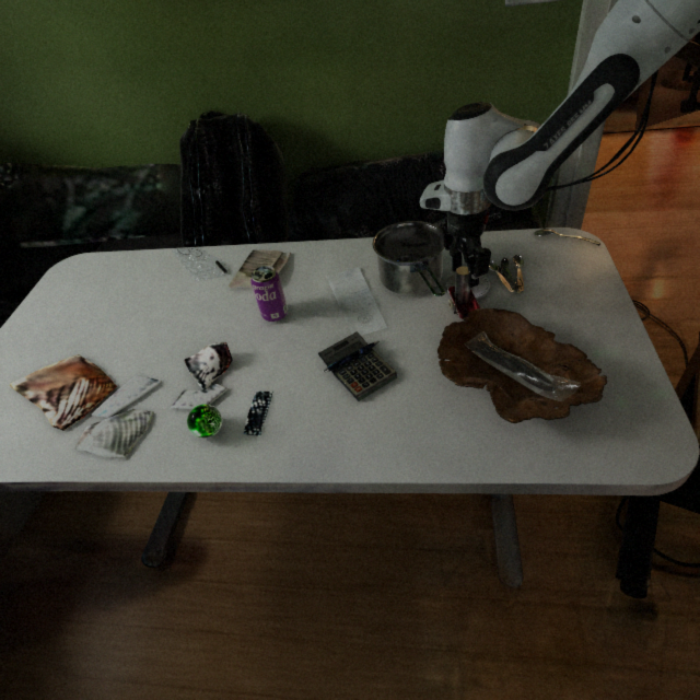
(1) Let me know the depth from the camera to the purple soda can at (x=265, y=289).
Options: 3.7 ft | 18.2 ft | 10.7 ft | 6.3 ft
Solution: 3.7 ft
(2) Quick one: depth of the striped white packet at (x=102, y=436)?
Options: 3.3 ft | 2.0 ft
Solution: 3.3 ft
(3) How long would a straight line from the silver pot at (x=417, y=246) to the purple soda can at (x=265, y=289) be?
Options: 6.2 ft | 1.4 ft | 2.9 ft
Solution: 1.4 ft
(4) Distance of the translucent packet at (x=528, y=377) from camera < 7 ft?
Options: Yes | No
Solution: Yes
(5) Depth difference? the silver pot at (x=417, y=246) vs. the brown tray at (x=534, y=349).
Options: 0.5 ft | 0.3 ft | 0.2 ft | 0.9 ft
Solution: 0.9 ft
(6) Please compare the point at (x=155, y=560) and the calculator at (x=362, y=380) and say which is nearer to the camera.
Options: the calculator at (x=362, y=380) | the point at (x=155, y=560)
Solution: the calculator at (x=362, y=380)
